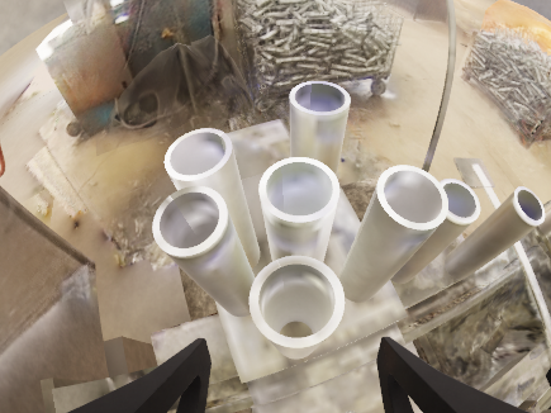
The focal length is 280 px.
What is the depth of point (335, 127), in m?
0.196
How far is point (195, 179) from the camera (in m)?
0.157
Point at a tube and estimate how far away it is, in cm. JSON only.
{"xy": [295, 281], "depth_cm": 16.1}
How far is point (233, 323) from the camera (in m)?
0.282
